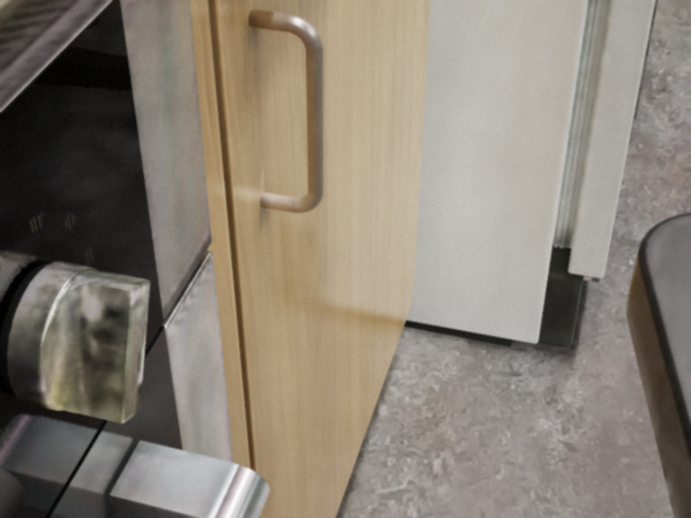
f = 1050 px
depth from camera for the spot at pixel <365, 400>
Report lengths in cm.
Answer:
Roughly 94.7cm.
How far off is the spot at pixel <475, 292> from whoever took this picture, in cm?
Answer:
Around 118.7cm.
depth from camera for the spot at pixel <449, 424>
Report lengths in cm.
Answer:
Looks like 114.1cm.
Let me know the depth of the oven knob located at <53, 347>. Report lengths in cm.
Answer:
It's 25.8cm away.
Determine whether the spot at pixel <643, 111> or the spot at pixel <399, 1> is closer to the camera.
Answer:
It looks like the spot at pixel <399, 1> is nearer.
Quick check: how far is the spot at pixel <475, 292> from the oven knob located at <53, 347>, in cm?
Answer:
approx 95.5cm
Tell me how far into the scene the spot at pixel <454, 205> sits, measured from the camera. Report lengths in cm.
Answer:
About 111.9cm.
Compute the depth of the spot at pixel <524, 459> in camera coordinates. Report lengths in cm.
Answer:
Its depth is about 110.3cm.
